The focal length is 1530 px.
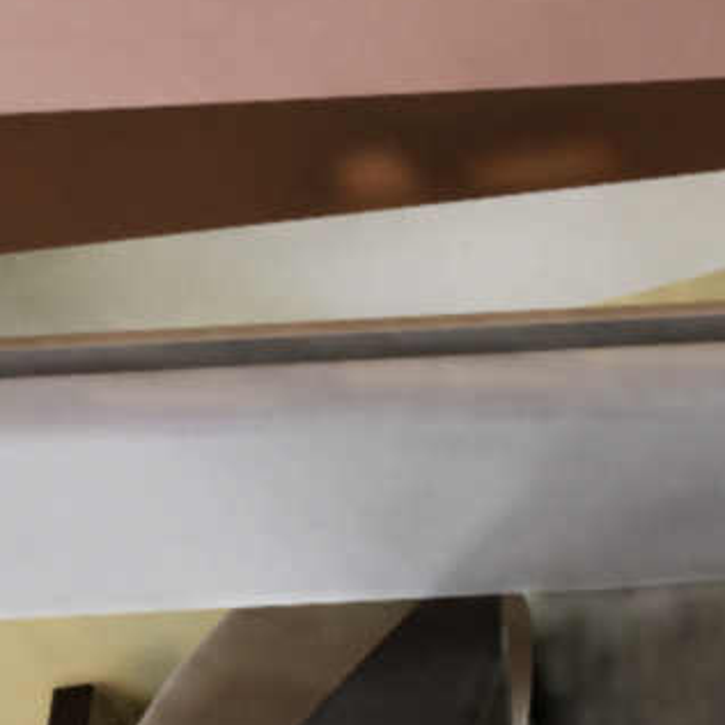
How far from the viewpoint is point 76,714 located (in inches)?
55.33

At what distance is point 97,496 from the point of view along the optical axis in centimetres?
8.4

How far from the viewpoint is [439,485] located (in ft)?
0.27

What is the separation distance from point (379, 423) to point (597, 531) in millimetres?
14

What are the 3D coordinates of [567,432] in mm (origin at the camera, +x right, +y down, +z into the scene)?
(11, 4, 80)

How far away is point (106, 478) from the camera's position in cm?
8.3

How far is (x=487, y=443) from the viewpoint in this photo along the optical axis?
8.1cm

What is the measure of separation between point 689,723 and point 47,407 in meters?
0.04

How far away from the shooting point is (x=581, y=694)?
0.09 meters

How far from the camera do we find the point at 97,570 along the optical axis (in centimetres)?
8.8

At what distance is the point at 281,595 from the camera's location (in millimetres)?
88

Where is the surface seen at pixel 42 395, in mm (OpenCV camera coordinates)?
(-17, 2, 83)

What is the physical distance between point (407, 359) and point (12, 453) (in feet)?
0.07

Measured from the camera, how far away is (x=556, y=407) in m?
0.08

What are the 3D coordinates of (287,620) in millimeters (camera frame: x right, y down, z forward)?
(-6, 21, 132)
